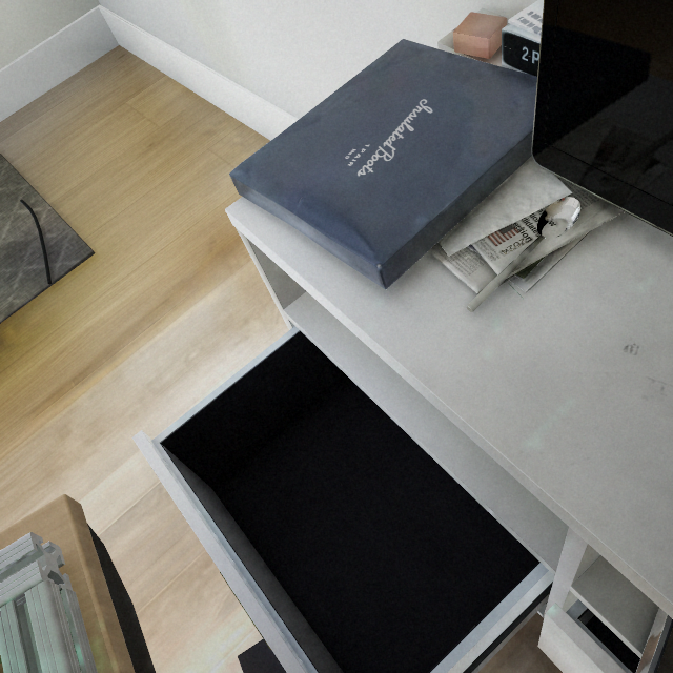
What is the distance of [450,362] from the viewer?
594mm

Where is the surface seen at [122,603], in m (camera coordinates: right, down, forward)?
(-0.164, 0.204, 0.479)

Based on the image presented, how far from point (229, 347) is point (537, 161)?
92.5cm

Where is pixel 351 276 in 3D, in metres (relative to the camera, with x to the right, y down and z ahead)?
(0.017, -0.065, 0.678)

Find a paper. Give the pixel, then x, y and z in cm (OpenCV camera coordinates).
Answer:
(539, 194), at (21.2, -14.8, 65.1)

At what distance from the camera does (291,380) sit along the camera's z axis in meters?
1.03

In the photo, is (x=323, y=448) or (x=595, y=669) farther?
(x=323, y=448)

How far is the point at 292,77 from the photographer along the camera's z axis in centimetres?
147.9

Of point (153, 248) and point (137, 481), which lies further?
point (153, 248)

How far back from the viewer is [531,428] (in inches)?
21.33

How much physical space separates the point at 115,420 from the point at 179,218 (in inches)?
23.89

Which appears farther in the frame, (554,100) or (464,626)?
(464,626)

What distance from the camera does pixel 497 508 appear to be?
2.331 ft

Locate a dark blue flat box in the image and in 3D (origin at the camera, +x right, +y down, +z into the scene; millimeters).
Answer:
[352, 178], at (18, -176, 695)

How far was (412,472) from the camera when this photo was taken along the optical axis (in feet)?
3.31

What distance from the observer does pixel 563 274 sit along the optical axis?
24.35 inches

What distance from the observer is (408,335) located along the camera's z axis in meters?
0.62

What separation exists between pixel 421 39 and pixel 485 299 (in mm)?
635

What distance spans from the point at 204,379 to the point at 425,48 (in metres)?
0.85
